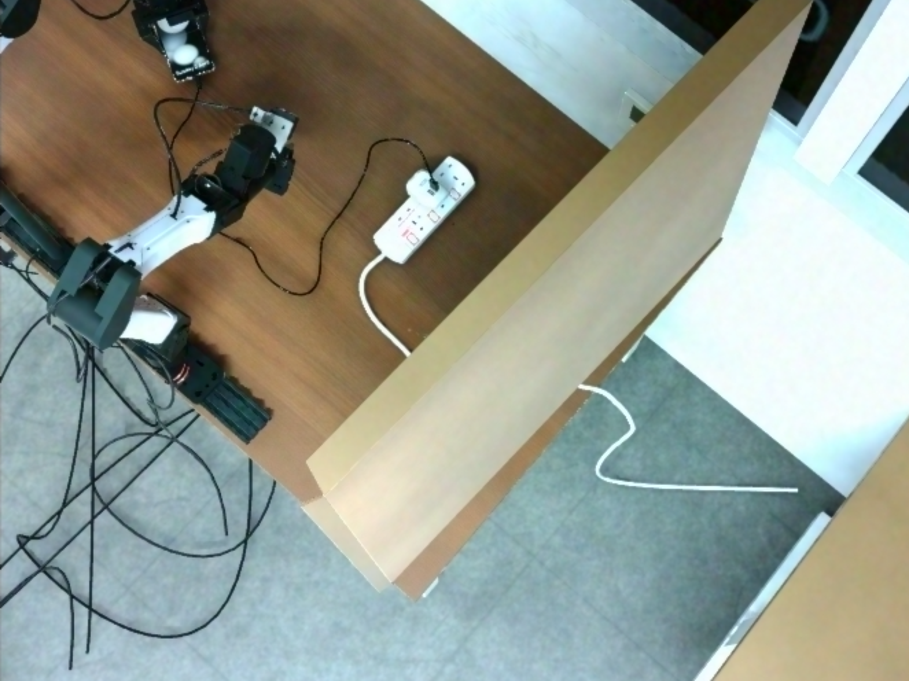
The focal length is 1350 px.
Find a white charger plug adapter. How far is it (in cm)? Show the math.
Location: (424, 194)
Endpoints: (411, 178), (443, 202)
Size in pixels = √((443 - 411)² + (202 - 178)²) = 40 px
Real size ≈ 6.7 cm
Distance = focal length × real size / size in pixels = 1350 × 6.7 / 40 = 226.1 cm
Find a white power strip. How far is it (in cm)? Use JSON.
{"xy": [412, 231], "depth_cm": 228.0}
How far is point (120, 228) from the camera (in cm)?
227.9
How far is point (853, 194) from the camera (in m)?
1.982
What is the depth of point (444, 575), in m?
2.862
